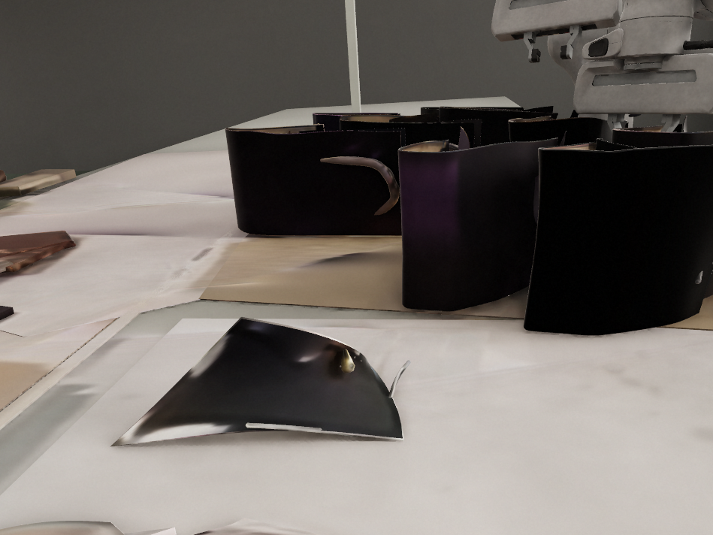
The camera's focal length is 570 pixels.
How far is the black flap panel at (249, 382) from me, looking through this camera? Depth: 55.0 centimetres.
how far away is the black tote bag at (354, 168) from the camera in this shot The depth is 111.0 centimetres.
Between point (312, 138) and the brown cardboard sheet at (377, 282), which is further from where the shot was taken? Point (312, 138) is further away.
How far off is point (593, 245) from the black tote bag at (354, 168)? About 55.6 centimetres.
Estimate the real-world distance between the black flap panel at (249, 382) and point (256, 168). About 68.9 centimetres apart.
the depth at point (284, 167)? Point (284, 167) sits about 113.9 centimetres away.
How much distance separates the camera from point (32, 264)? Estimated at 112.1 centimetres.
